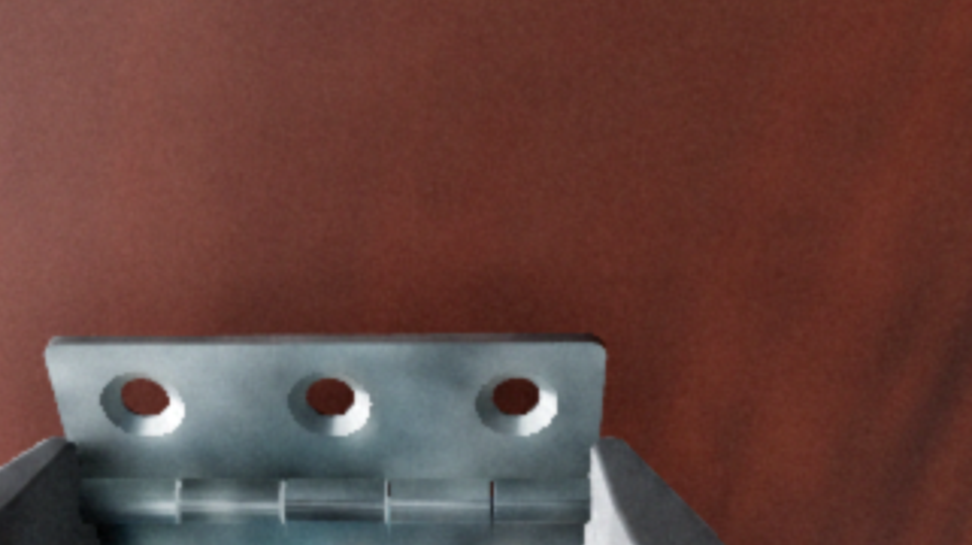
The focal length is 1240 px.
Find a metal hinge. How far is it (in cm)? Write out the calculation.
Location: (249, 467)
Endpoints: (82, 476), (590, 476)
Apparent size = 590 - 82 = 508 px
True size ≈ 4.5 cm
Depth = focal length · true size / apparent size = 1240 · 4.5 / 508 = 11.0 cm
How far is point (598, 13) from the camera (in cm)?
10.7
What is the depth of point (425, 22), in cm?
10.8
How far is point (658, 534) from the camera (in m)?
0.087
